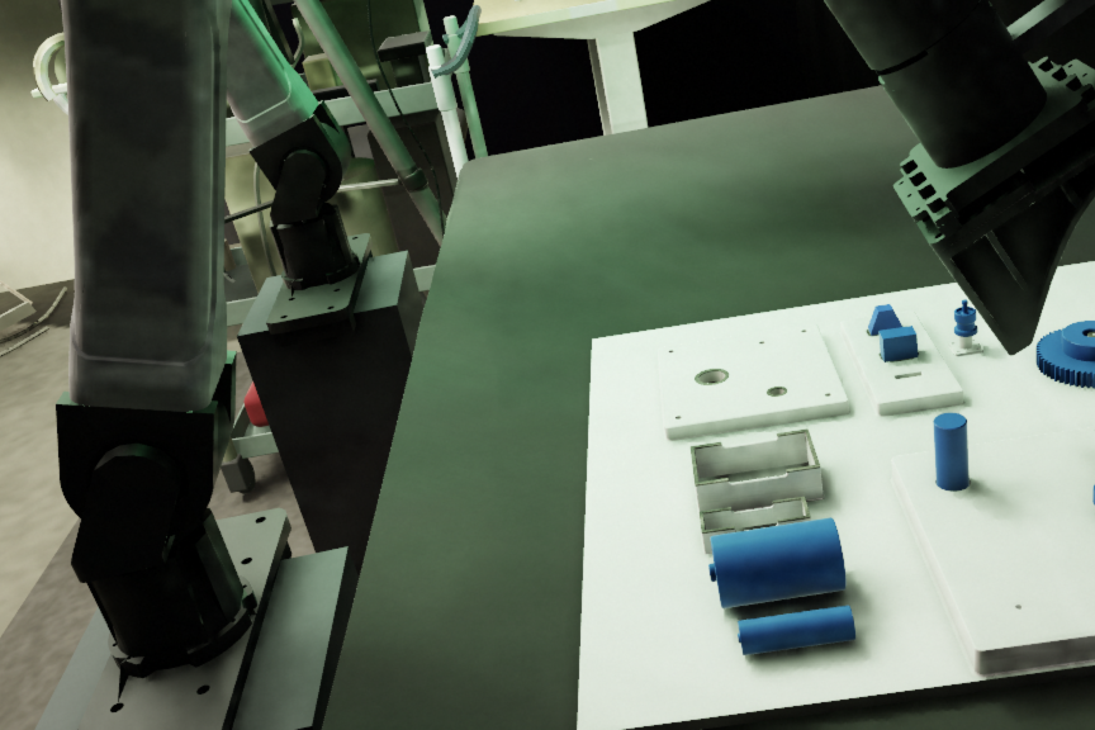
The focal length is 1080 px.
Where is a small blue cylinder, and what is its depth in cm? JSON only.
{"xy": [954, 455], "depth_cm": 52.4}
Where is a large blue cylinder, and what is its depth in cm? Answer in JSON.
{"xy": [809, 565], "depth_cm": 48.3}
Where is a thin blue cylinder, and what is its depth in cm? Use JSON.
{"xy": [801, 629], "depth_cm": 46.4}
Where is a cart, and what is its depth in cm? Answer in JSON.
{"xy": [440, 60], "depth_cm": 188.9}
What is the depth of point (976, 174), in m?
0.47
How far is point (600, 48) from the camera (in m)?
2.30
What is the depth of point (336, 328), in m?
0.92
